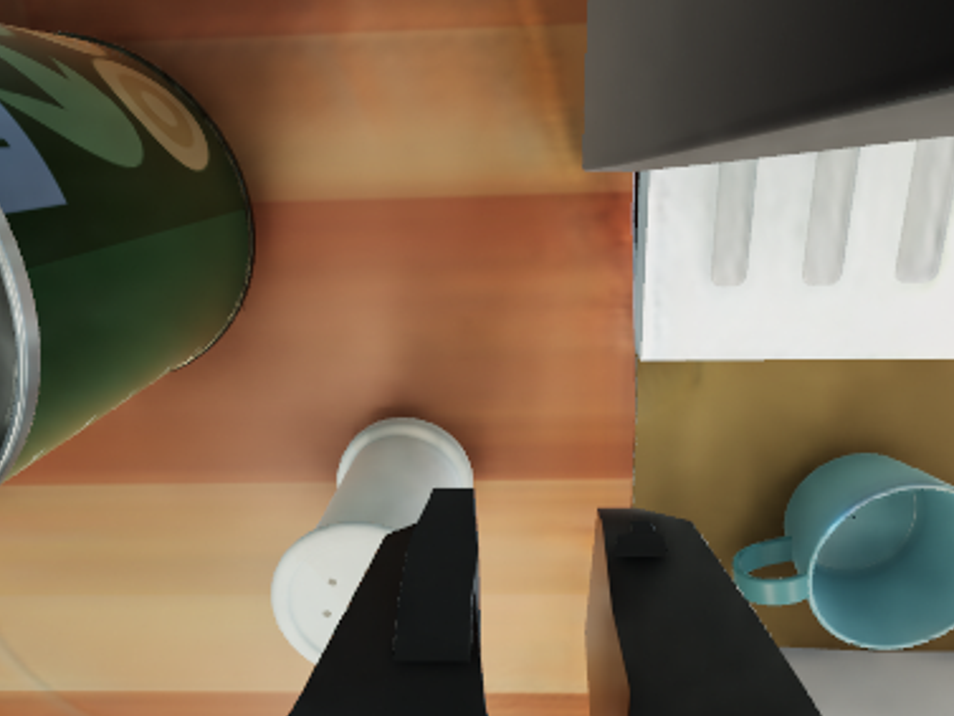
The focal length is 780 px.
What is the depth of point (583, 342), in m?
0.16
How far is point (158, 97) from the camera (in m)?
0.13
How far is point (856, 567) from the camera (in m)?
0.29
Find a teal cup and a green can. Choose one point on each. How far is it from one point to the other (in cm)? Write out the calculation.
Teal cup: pixel (894, 562), depth: about 28.2 cm
Green can: pixel (51, 180), depth: about 9.2 cm
Difference in the image plane: about 20.8 cm
Depth difference = 28.2 - 9.2 = 19.0 cm
Distance = sqrt(difference in the image plane^2 + depth difference^2) = sqrt(20.8^2 + 19.0^2) = 28.2 cm
